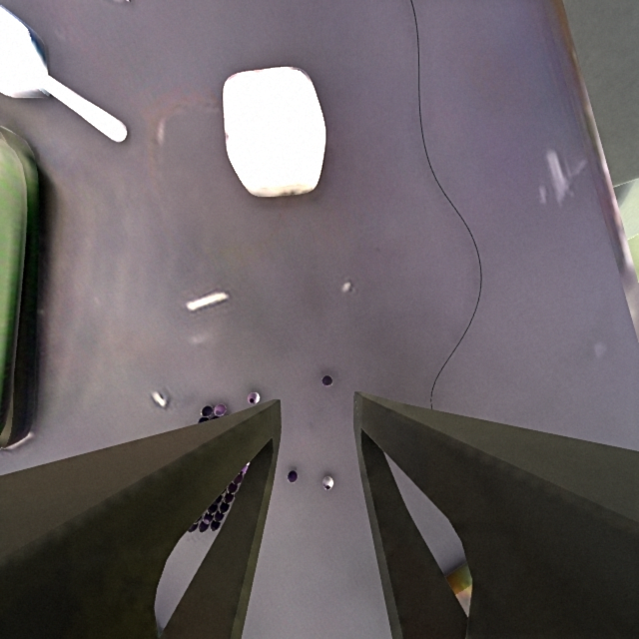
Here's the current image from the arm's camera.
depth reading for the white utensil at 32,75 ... 4 in
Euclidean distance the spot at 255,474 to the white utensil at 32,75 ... 7 in
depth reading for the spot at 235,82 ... 4 in
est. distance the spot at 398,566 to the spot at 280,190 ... 5 in
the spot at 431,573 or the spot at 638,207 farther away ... the spot at 638,207
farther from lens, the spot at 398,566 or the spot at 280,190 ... the spot at 280,190
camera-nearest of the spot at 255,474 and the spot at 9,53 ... the spot at 255,474
